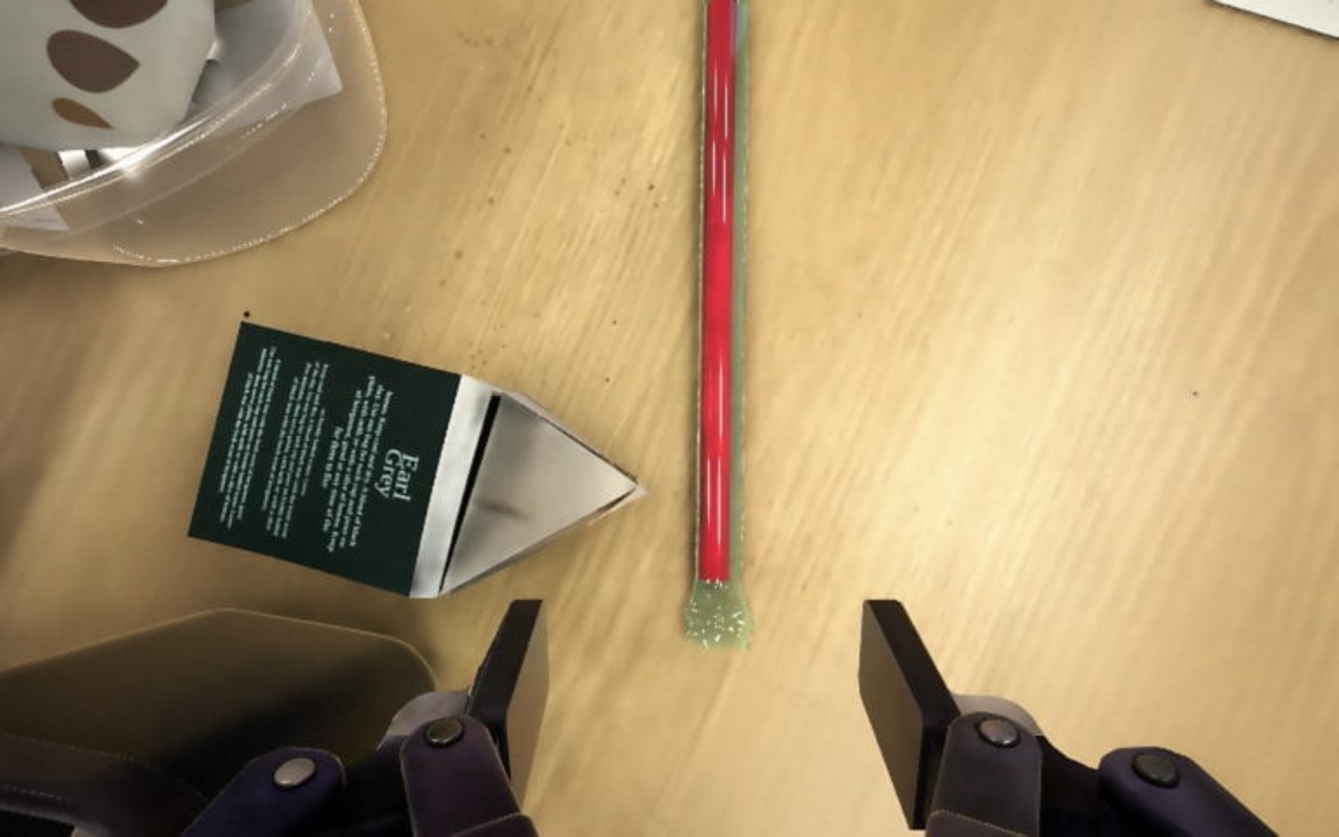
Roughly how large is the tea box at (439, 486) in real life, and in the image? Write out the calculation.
Real size ≈ 12.4 cm
Edges: (214, 430), (588, 524)
Apparent size = √((588 − 214)² + (524 − 430)²) = 386 px
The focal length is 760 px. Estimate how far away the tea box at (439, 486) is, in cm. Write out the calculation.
Depth = focal length × real size / apparent size = 760 × 12.4 / 386 = 24.4 cm
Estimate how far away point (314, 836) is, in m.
0.096
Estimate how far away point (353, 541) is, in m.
0.232
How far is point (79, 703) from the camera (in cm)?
17.6
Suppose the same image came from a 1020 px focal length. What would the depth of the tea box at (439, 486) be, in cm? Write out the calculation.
Depth = focal length × real size / apparent size = 1020 × 12.4 / 386 = 32.8 cm
